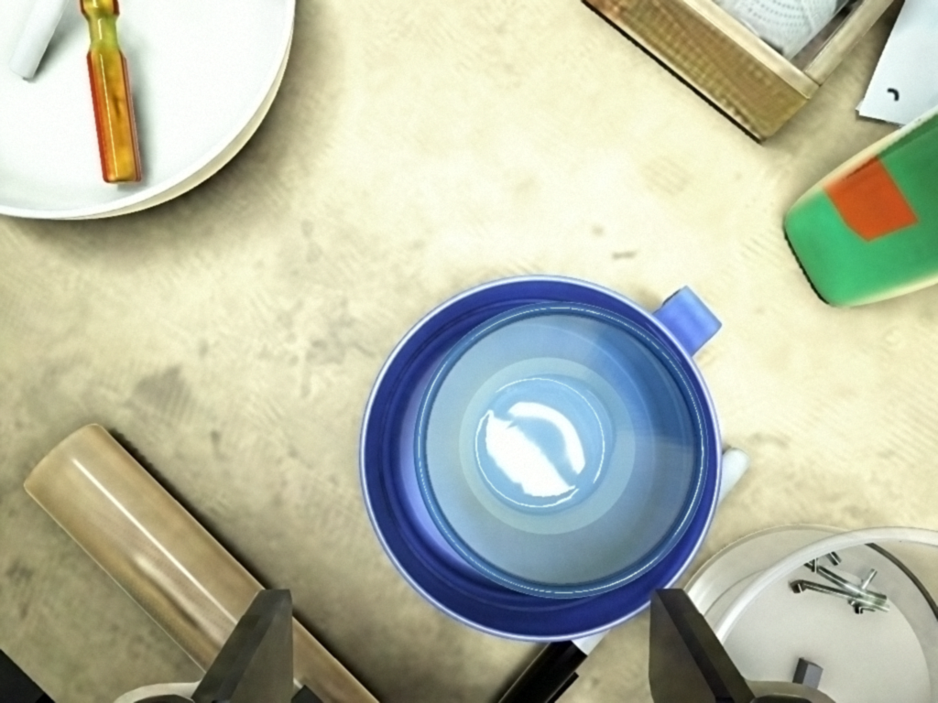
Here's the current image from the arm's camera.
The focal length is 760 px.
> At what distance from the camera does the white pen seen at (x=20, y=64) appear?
0.266 m
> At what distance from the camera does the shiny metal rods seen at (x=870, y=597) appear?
0.258 m
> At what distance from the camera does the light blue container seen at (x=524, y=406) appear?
0.264 m
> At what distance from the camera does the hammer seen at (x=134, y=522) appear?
0.243 m
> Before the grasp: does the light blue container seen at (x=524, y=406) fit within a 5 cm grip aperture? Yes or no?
No
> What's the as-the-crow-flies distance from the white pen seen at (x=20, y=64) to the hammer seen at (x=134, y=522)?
0.165 m
